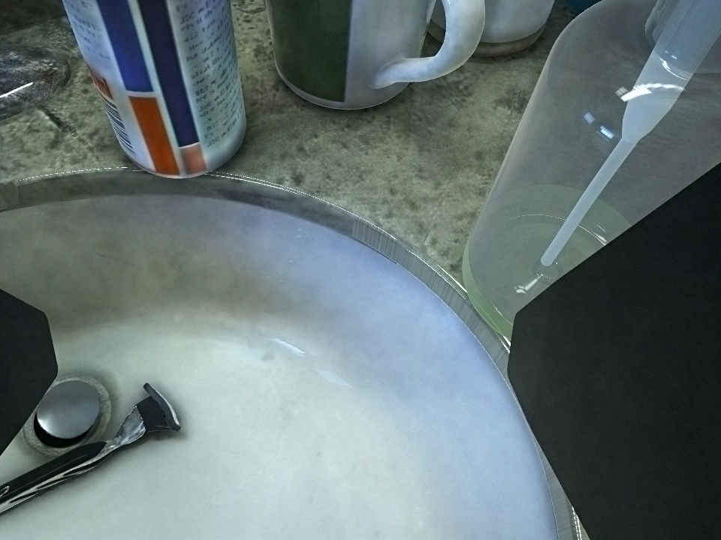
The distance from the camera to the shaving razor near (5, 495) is 35.0cm.
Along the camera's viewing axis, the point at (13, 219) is 31.9cm out.
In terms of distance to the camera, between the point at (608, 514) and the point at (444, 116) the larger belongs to the point at (444, 116).
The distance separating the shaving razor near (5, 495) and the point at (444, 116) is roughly 32.0cm.
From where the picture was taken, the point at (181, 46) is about 23.8cm away.
